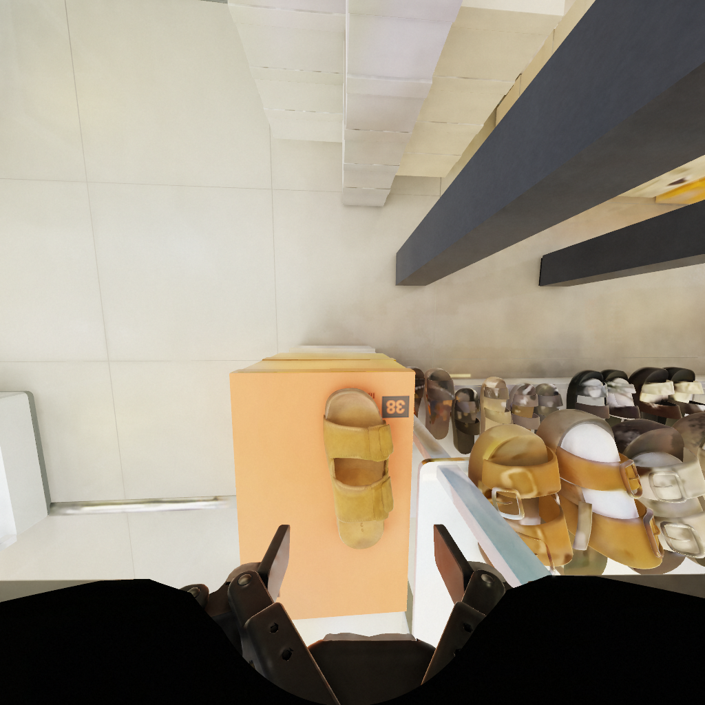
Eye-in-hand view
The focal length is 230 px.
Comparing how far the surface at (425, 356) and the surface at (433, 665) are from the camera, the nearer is the surface at (433, 665).
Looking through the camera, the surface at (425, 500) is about 359 millimeters away.
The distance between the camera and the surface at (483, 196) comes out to 330 millimeters.
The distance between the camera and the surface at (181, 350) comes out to 828 millimeters.
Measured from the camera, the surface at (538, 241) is 864 millimeters away.
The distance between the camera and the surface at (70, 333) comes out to 798 millimeters.
